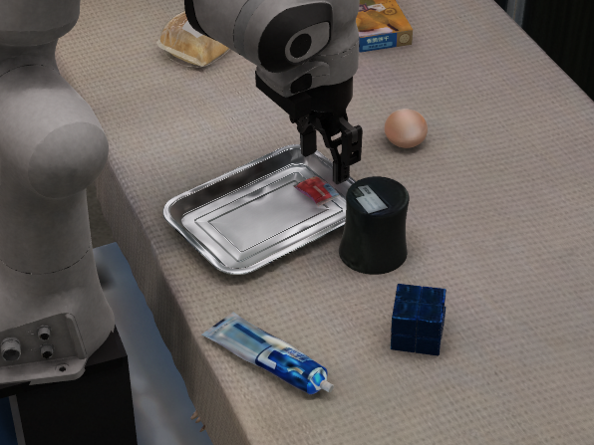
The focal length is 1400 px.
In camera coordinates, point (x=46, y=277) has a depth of 1.60 metres.
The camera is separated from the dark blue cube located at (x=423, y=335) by 1.69 metres.
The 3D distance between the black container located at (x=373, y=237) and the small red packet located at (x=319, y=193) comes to 0.16 metres.
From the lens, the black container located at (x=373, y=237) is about 1.78 metres away.
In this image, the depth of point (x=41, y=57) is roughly 1.50 metres.
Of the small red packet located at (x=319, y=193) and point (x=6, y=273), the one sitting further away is the small red packet located at (x=319, y=193).
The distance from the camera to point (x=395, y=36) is 2.20 metres.
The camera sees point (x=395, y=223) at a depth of 1.78 metres.
